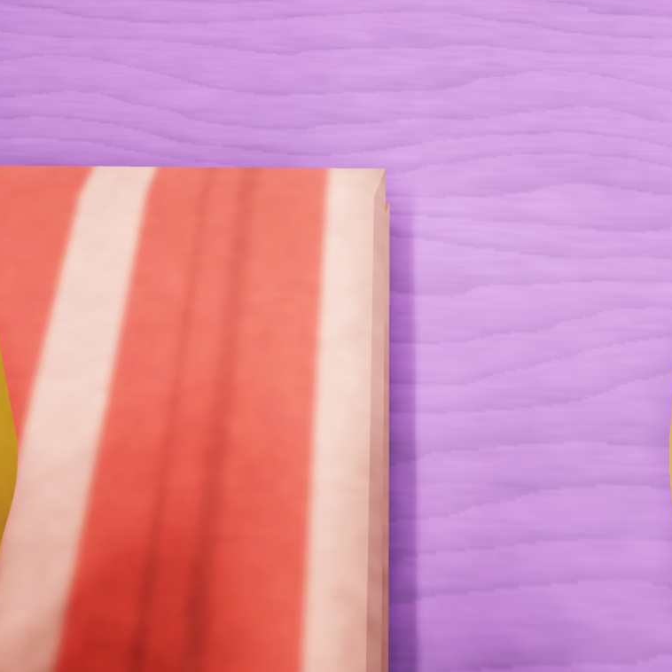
Input: Would you say the surface at column 58, row 68 is behind the surface at column 287, row 299, depth-wise, from the camera's view? Return a boolean.
Output: True
Input: How far away from the viewer does the surface at column 206, row 474 sit (centimeters)? Don't use digits.
Output: Ten centimetres.
Input: Straight-line distance, the surface at column 154, row 238 to the surface at column 58, row 68 (centimeters)? Don't use digits.
Output: Four centimetres.
Input: The surface at column 498, row 206 from the surface at column 206, row 474, distance (centimeters)? Don't use digits.
Output: Five centimetres.
Input: Depth order question: does the surface at column 498, row 206 come after the surface at column 540, row 564 going away from the camera? Return a boolean.
Output: True
